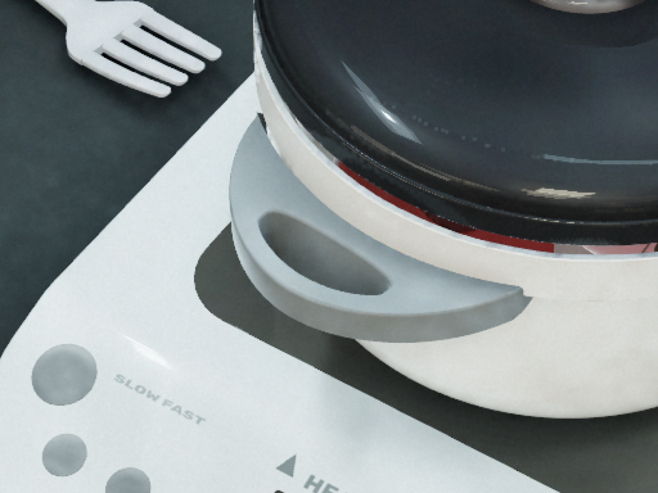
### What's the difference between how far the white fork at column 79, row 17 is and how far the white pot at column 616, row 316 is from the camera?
My estimate is 6.0 inches.

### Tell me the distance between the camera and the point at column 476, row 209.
Close to 15.2 inches.

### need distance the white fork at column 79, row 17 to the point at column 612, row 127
Just about 7.9 inches.

